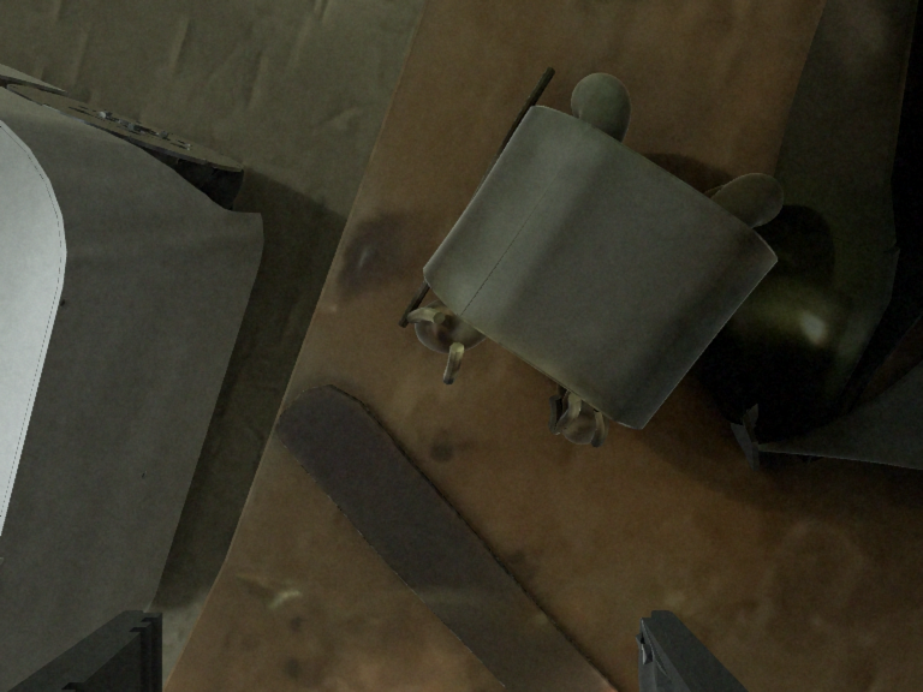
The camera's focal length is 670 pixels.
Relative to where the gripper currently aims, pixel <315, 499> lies 1.3 inches to the left and 0.3 inches up.
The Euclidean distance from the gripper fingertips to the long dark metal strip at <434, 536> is 3.3 inches.
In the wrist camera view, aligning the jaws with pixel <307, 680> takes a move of 1.6 inches to the left and 2.2 inches down.
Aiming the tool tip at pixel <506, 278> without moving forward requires 0.8 inches to the right and 2.6 inches up.
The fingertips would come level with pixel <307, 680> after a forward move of 4.1 inches.
